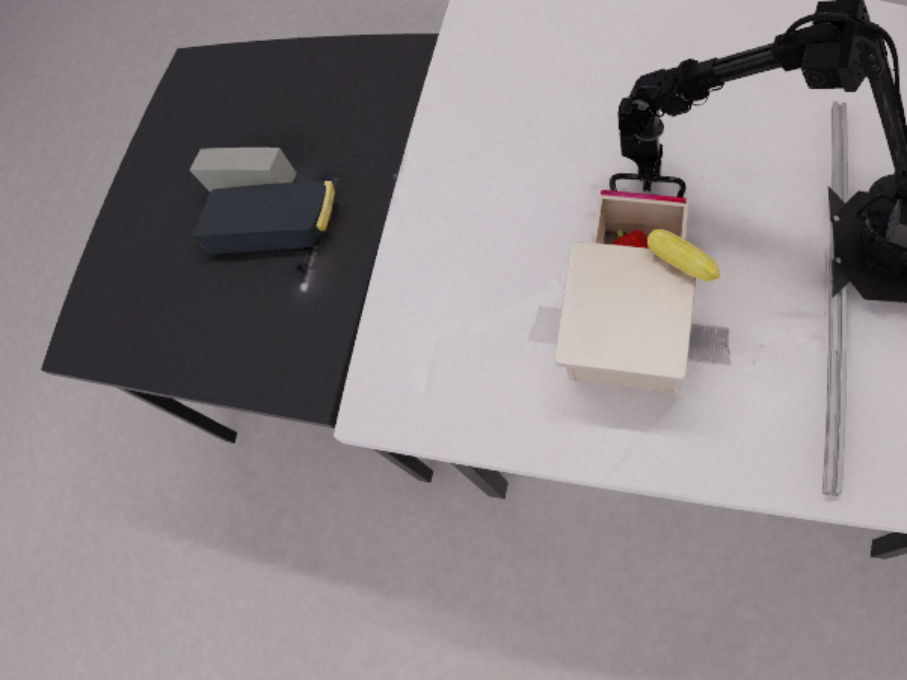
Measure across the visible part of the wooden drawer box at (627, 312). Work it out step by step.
Actual size ≈ 17.0 cm
Edge pixels: (617, 385), (636, 247)
Size in the image = √((636 − 617)² + (385 − 247)²) = 139 px
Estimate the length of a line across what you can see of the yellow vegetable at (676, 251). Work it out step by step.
Actual size ≈ 9.4 cm
Edge pixels: (648, 234), (719, 277)
Size in the image = √((719 − 648)² + (277 − 234)²) = 83 px
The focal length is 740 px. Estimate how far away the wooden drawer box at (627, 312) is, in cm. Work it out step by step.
Distance = focal length × actual size ÷ size in the image = 740 × 17.0 ÷ 139 = 90.5 cm
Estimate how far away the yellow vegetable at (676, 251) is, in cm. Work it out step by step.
Distance = focal length × actual size ÷ size in the image = 740 × 9.4 ÷ 83 = 83.8 cm
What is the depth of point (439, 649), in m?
1.552
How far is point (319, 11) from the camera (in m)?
2.192
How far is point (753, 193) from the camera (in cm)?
95.1
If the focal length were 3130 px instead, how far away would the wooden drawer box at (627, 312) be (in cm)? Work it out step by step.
Distance = focal length × actual size ÷ size in the image = 3130 × 17.0 ÷ 139 = 382.8 cm
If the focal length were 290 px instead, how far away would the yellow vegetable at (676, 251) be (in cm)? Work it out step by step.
Distance = focal length × actual size ÷ size in the image = 290 × 9.4 ÷ 83 = 32.8 cm
